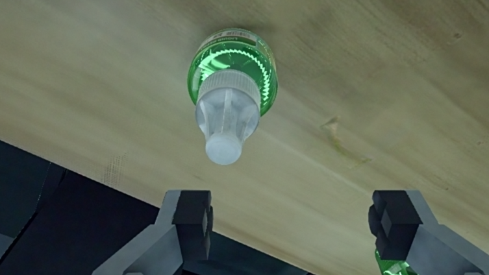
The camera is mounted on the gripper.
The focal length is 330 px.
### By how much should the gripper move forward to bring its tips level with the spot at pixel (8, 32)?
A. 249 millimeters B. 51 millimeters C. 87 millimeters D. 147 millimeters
C. 87 millimeters

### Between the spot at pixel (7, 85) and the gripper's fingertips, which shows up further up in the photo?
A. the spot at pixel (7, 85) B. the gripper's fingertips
A. the spot at pixel (7, 85)

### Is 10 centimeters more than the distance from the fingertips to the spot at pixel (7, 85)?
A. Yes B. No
B. No

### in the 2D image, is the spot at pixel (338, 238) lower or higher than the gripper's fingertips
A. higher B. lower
B. lower

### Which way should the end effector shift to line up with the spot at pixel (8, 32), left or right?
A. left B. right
A. left

